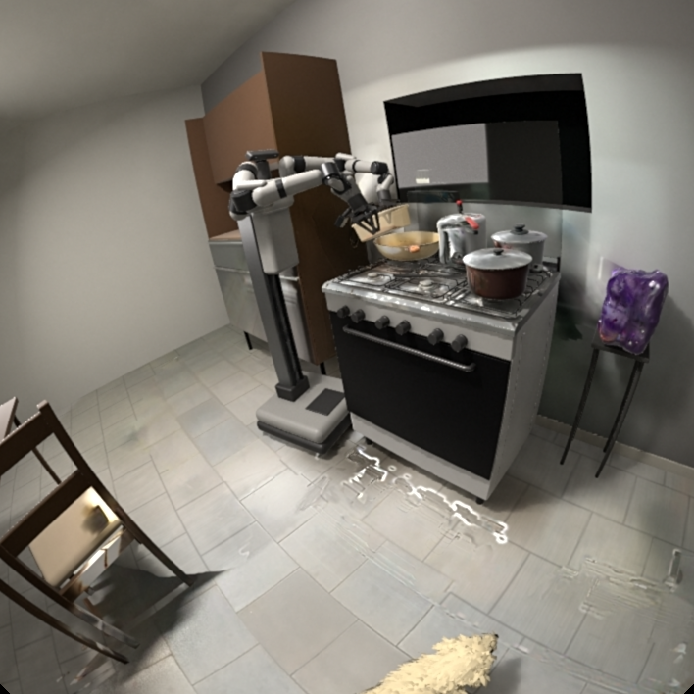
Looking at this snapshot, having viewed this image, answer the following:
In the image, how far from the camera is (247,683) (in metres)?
0.709

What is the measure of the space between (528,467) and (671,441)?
0.768 metres

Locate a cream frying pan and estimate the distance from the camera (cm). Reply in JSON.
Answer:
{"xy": [399, 247], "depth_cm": 129.7}

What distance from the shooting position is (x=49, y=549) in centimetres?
68.1

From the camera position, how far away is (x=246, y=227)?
1.441 metres

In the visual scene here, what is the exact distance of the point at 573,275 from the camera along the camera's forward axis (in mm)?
1183

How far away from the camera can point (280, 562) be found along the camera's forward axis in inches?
46.49

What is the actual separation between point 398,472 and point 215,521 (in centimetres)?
91.6

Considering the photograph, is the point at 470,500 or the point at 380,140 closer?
the point at 470,500

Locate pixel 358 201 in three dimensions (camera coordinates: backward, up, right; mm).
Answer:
(-1029, 473, 37)

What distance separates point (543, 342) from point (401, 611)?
112.1 cm

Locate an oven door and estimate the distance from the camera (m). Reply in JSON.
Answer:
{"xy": [404, 385], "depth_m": 1.232}

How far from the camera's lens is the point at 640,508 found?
983 mm

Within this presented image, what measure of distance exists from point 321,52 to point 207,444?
249.5 centimetres

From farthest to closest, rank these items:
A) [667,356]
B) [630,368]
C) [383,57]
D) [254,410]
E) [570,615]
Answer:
[254,410]
[383,57]
[630,368]
[667,356]
[570,615]

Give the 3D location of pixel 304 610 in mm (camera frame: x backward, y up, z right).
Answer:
(-982, -976, -157)

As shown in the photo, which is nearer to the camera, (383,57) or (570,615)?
(570,615)

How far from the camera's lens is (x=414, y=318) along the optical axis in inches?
41.61

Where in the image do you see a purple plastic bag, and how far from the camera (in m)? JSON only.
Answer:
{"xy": [629, 328], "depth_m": 0.844}

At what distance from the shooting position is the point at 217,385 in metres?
2.477
